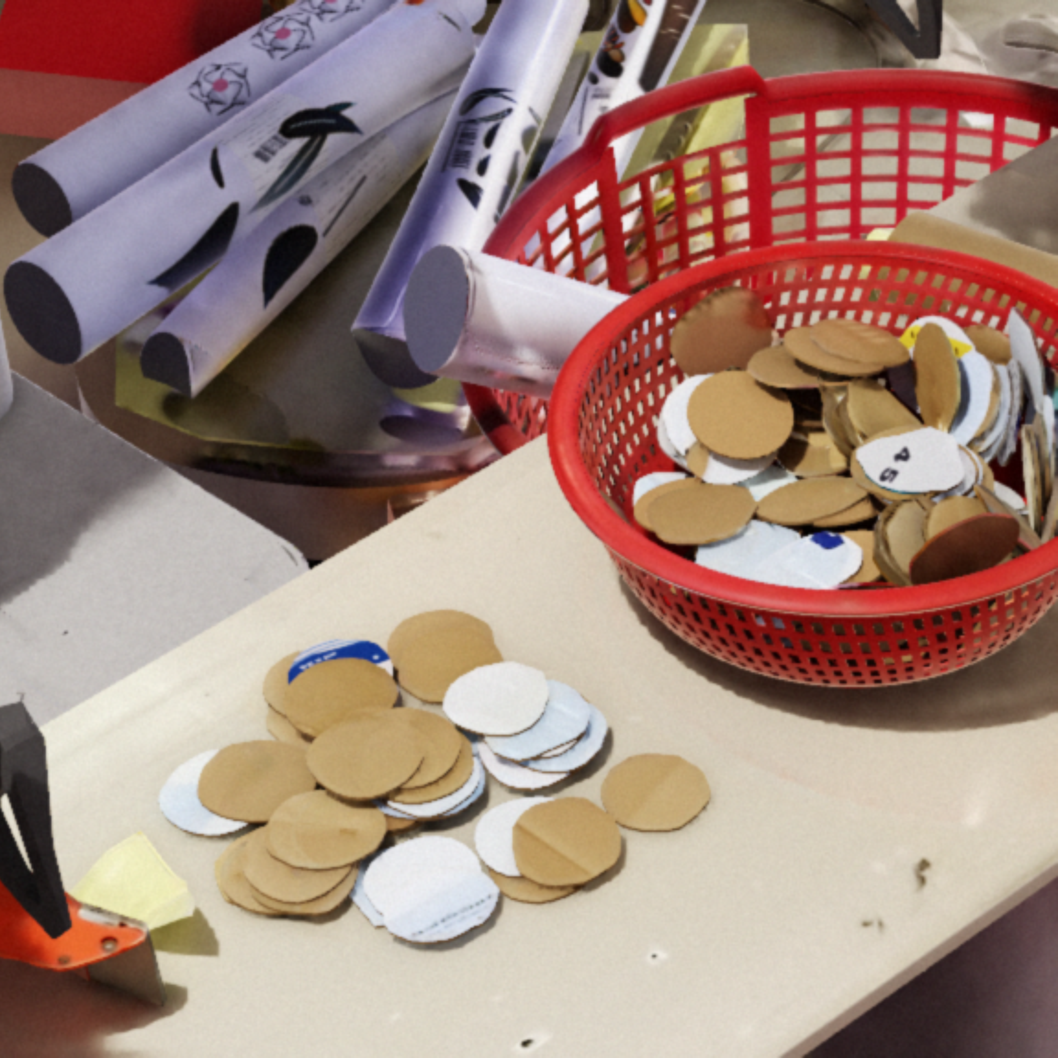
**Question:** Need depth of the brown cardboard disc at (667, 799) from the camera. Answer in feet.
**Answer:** About 5.4ft

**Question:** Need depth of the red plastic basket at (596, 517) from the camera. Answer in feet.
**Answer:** About 5.4ft

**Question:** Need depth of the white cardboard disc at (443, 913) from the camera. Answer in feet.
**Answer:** About 5.2ft

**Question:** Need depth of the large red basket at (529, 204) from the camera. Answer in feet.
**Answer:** About 7.2ft

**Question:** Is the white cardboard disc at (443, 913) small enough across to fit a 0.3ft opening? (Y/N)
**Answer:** Y

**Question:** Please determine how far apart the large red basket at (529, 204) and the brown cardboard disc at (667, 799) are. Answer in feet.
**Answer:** About 2.1ft

